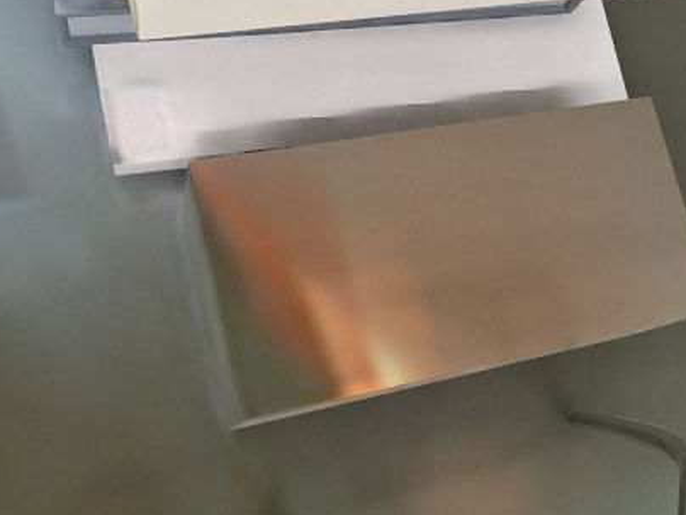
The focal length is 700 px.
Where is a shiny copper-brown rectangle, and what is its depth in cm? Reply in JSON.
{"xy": [365, 282], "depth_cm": 20.2}
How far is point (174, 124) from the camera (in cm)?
23.9
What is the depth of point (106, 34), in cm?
23.8
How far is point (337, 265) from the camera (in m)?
0.201
